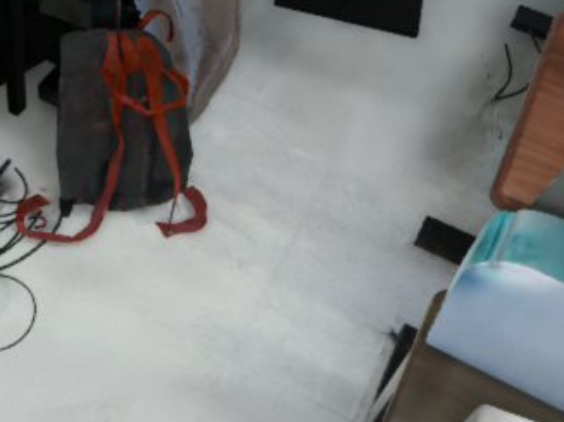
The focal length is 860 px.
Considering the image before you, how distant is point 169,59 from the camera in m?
1.794

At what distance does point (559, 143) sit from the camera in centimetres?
98.2

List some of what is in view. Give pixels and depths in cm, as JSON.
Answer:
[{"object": "rucksack", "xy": [121, 124], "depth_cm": 166.7}, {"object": "teal pale-blue box", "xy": [523, 331], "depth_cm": 88.3}]

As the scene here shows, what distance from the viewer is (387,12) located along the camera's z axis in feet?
7.263

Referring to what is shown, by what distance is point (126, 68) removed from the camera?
5.400 ft

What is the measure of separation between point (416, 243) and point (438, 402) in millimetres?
894

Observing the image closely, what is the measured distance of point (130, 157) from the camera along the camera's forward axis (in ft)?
5.532

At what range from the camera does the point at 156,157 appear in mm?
1715

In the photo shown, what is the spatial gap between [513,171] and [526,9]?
147.6 centimetres

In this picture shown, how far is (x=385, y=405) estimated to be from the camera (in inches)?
53.33

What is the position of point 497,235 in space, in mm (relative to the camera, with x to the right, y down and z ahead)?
(199, 22, 865)

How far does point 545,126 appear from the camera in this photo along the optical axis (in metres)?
0.994

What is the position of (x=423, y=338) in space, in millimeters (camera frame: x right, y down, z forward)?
(147, 137, 968)
